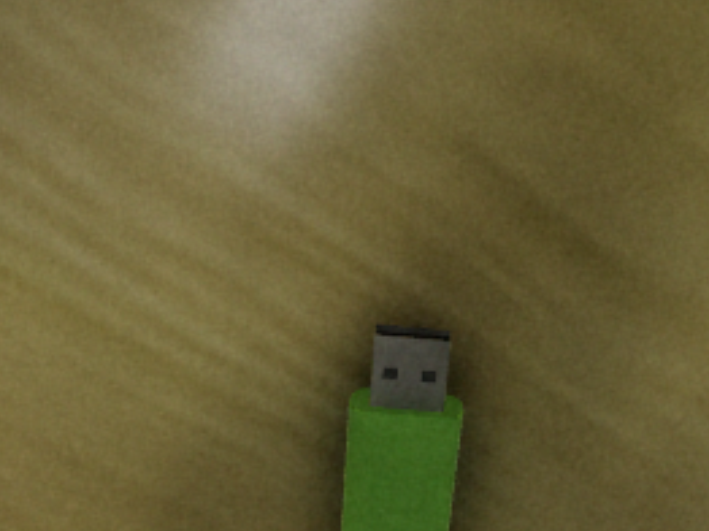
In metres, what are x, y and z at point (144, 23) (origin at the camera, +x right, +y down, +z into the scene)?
(-0.028, -0.033, 0.111)

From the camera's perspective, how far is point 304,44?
0.11 m

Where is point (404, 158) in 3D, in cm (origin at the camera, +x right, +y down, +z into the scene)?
(0.8, -1.6, 11.3)

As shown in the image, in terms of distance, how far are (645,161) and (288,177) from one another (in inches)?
2.13

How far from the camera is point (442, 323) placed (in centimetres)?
12.0

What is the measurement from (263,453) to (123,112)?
6.0 centimetres

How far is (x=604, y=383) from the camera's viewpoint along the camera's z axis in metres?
0.12

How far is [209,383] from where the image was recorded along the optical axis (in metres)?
0.13

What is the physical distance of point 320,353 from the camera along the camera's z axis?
0.12 meters

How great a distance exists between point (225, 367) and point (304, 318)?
1.6cm

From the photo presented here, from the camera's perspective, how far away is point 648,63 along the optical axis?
0.342 ft

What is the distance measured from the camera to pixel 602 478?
0.414ft

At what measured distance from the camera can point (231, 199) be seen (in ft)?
0.39
